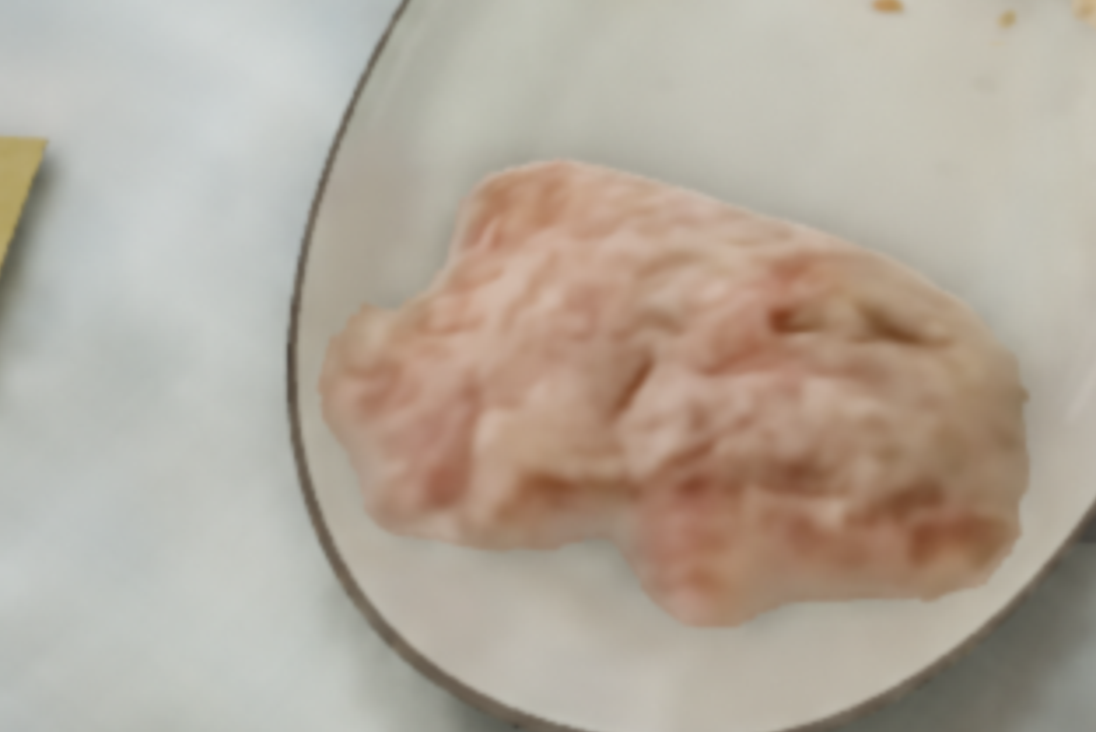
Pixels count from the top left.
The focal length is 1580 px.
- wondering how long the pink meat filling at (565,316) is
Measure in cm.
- 15 centimetres.
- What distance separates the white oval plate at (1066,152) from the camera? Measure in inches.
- 15 inches.
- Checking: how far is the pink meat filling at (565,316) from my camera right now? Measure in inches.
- 13 inches.
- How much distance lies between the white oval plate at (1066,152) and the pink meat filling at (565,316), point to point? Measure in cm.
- 13 centimetres.
